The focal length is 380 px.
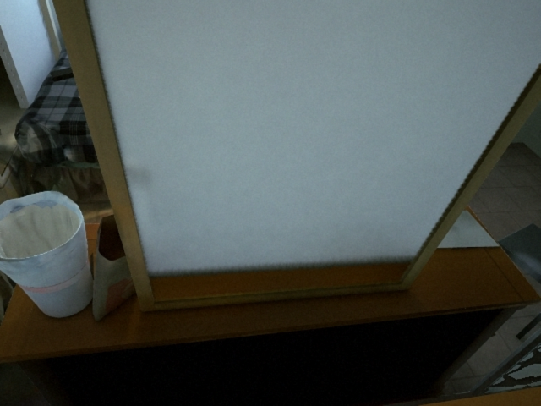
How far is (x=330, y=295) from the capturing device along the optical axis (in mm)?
1296

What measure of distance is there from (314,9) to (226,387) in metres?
1.372

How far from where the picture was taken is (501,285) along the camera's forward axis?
4.623 feet

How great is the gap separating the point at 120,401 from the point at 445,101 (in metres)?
1.455

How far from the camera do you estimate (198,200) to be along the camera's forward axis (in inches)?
34.47

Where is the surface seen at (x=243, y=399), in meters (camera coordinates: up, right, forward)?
(-0.827, -0.116, 1.589)

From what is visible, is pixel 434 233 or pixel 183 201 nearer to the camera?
pixel 183 201

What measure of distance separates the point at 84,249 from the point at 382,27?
928mm

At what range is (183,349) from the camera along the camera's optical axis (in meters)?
1.213

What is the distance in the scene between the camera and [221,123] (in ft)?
2.402

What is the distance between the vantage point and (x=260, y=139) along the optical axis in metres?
0.776

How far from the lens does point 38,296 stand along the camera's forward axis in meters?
1.043

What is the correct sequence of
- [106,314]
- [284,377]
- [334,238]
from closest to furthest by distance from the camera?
[334,238]
[106,314]
[284,377]

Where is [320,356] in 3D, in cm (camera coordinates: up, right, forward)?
(-57.9, 19.0, 142.4)

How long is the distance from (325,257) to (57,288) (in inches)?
29.86

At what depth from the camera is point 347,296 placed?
130.6 cm

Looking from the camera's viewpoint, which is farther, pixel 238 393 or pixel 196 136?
pixel 238 393
